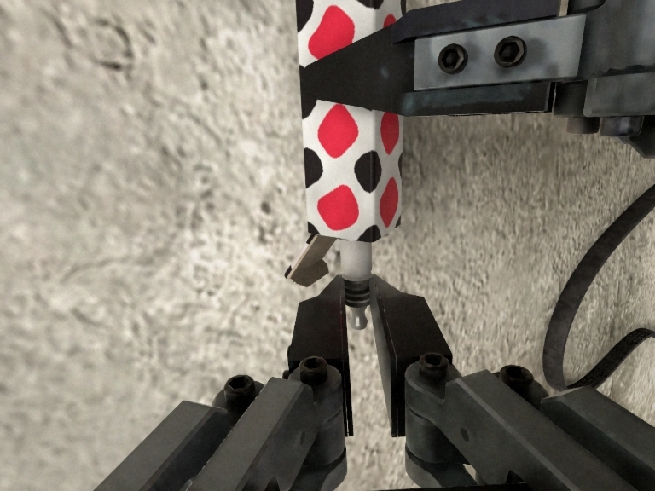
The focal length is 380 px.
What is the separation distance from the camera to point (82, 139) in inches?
4.57

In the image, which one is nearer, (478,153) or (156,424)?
(156,424)

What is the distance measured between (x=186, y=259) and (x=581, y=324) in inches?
15.46

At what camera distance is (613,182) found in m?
0.34

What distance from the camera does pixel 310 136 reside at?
109 mm

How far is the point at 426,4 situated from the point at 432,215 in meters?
0.10

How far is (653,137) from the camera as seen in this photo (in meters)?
0.06

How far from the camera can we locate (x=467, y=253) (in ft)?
0.80

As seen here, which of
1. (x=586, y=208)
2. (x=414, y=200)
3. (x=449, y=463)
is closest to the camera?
(x=449, y=463)

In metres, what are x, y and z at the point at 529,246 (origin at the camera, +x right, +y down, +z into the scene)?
(0.151, 0.001, 0.285)

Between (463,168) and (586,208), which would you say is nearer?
(463,168)

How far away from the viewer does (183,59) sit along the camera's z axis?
12.7 centimetres

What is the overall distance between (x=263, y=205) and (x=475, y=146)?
5.43 inches

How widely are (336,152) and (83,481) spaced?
0.489ft

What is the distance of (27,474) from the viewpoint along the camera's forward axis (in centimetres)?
12.9

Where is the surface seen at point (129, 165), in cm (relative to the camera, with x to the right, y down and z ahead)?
(-6.5, -2.6, 12.5)

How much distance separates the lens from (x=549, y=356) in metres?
0.34
